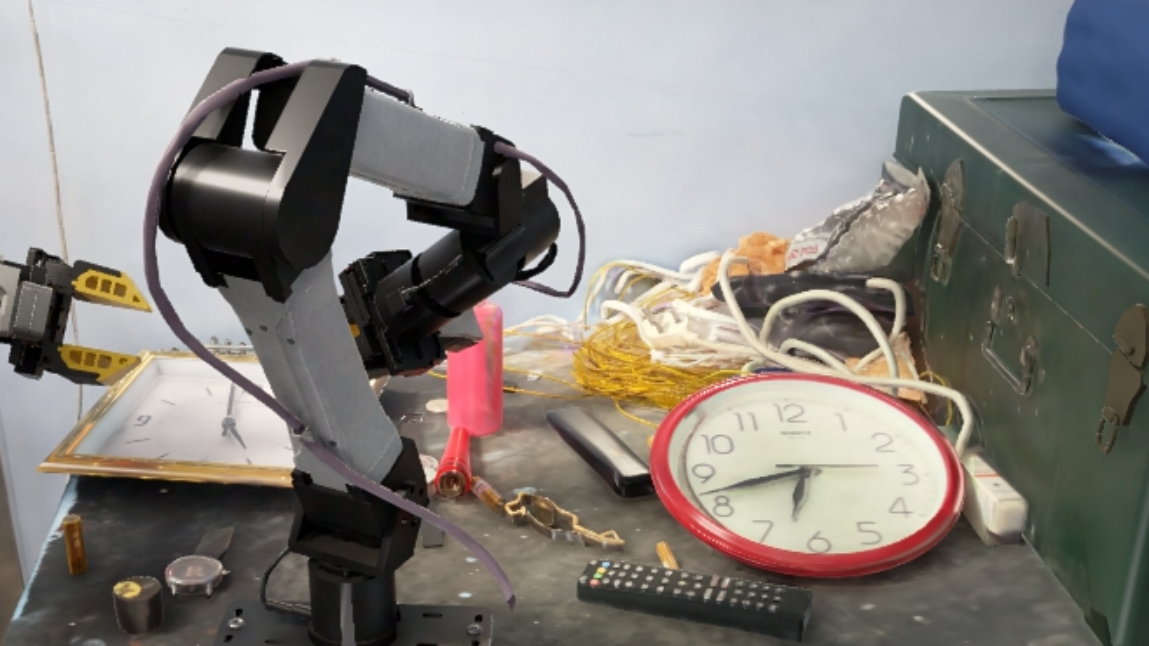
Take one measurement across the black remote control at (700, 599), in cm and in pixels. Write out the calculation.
True span: about 18.2 cm
Edge pixels: (578, 581), (810, 616)
Apparent span = sqrt((810 - 578)^2 + (616 - 581)^2) = 235 px
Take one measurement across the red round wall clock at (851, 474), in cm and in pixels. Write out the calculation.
True span: about 26.7 cm
Edge pixels: (651, 474), (963, 474)
Apparent span = 963 - 651 = 312 px
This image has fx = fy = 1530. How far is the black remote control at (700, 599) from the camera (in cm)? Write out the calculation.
Distance from the camera = focal length * true span / apparent span = 1530 * 18.2 / 235 = 118.5 cm
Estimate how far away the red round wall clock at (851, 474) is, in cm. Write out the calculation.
Distance from the camera = focal length * true span / apparent span = 1530 * 26.7 / 312 = 130.9 cm
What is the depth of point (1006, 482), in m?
1.312
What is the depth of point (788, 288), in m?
1.511
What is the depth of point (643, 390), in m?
1.531
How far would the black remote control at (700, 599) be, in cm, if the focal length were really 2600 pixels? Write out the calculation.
Distance from the camera = focal length * true span / apparent span = 2600 * 18.2 / 235 = 201.4 cm
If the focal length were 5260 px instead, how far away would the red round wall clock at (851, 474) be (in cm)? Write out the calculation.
Distance from the camera = focal length * true span / apparent span = 5260 * 26.7 / 312 = 450.1 cm
